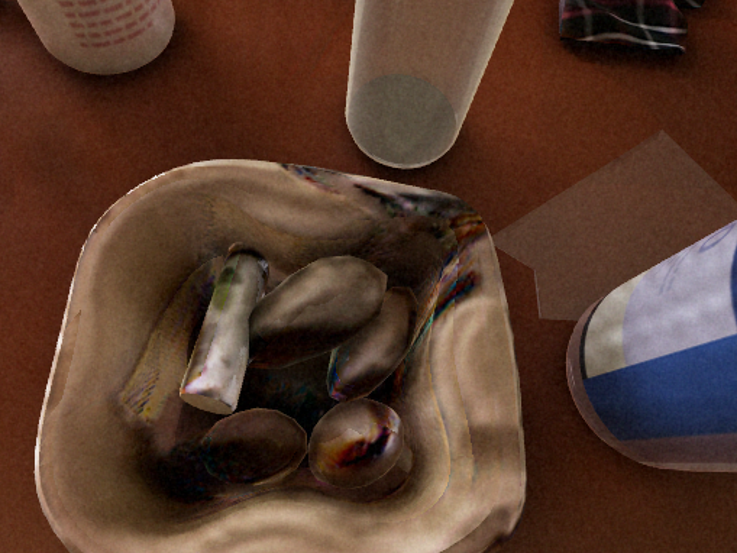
distance from camera to the small translucent bottle at (x=438, y=45) (centimetres) = 14
straight-line distance the spot at (x=688, y=313) to the small translucent bottle at (x=438, y=45) (centimetres) = 9
distance from camera to the brown nut at (x=359, y=436) (centimetres) = 12
range to the white tube at (x=223, y=322) (centimetres) = 12
the spot at (x=268, y=497) z-depth (centimetres) = 11
range the brown nut at (x=359, y=436) to the spot at (x=578, y=18) (centimetres) = 21
line length the spot at (x=268, y=497) to the white tube at (x=223, y=322) (centimetres) = 5
farther from viewpoint the spot at (x=688, y=313) vs the spot at (x=288, y=254) = spot at (x=288, y=254)
